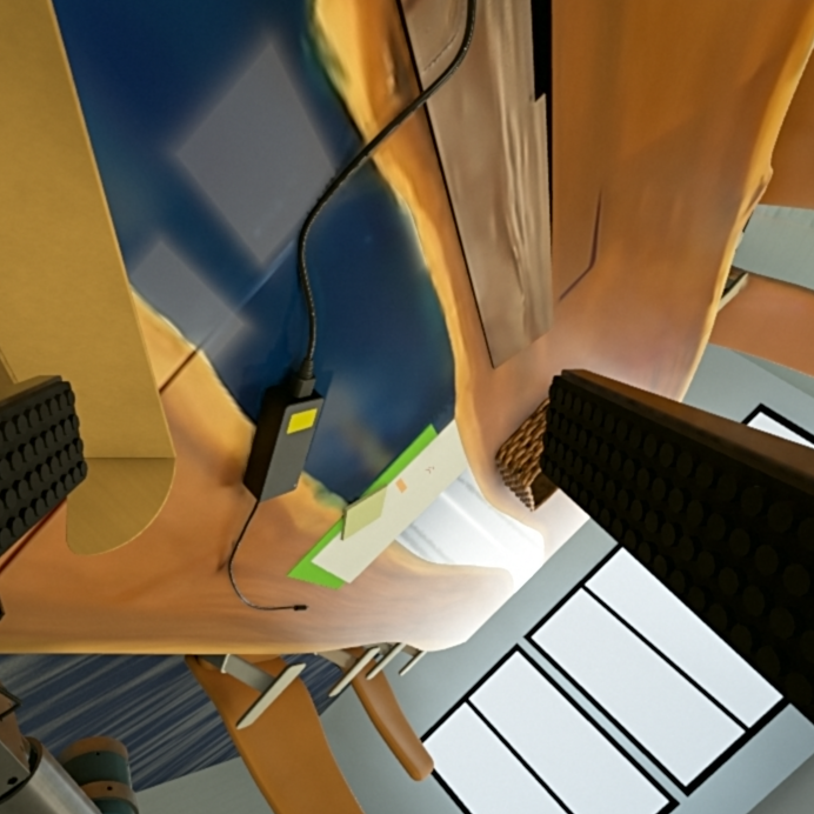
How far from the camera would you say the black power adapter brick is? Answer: 54.0 cm
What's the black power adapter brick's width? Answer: 5.6 cm
